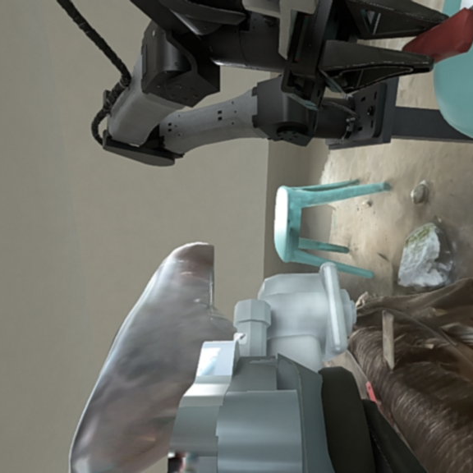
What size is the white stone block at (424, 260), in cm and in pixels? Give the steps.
Actual size: about 17.6 cm
Opposite edges: (424, 228), (424, 286)
Apparent size = 286 - 228 = 58 px
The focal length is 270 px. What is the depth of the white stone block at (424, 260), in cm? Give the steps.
Depth = focal length * actual size / apparent size = 270 * 17.6 / 58 = 81.9 cm
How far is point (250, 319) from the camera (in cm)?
8.9
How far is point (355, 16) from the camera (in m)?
0.204
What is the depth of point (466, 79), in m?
0.242
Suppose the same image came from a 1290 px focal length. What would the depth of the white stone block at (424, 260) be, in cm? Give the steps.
Depth = focal length * actual size / apparent size = 1290 * 17.6 / 58 = 391.4 cm
